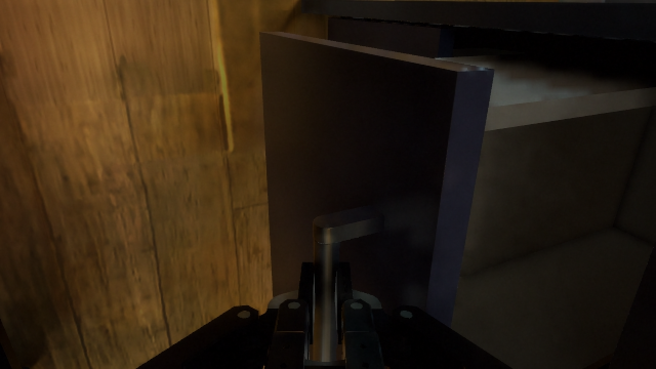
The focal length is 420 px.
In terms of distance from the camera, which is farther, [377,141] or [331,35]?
[331,35]

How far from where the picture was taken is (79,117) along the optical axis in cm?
59.2

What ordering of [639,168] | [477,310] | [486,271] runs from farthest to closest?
[639,168] → [486,271] → [477,310]

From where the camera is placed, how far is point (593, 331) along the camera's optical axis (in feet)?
1.363

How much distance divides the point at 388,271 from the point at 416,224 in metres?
0.038

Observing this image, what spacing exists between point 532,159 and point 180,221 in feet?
1.812

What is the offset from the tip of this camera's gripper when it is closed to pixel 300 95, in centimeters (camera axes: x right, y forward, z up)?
(-1.7, 5.8, 10.6)

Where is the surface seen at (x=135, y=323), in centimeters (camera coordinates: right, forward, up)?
(-34.7, 75.1, -25.1)

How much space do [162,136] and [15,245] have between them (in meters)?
0.265

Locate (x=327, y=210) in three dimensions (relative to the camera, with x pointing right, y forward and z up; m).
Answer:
(0.000, 0.262, -0.016)

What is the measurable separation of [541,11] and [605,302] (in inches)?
13.12

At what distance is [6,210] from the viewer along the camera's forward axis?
1.952 feet

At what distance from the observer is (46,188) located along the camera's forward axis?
1.990 ft

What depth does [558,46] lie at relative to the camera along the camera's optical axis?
1.035 feet

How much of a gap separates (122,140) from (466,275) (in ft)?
1.720

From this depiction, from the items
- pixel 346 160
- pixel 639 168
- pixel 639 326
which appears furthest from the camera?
pixel 639 168

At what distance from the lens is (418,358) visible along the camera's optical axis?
16.6 cm

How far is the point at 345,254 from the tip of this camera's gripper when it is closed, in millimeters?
40

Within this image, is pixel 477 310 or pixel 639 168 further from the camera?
pixel 639 168

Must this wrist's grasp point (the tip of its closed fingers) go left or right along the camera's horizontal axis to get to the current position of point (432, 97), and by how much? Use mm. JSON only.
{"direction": "right", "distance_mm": 40}

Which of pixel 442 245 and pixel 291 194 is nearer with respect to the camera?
pixel 442 245

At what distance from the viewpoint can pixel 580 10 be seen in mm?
277

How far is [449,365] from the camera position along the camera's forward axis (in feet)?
0.456

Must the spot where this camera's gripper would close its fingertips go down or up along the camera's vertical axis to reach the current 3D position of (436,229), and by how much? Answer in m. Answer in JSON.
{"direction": "up", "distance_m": 0.031}

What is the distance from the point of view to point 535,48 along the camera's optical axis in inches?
13.10

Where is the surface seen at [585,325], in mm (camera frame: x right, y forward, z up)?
(262, 423, -144)

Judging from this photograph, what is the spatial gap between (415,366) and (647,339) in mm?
214
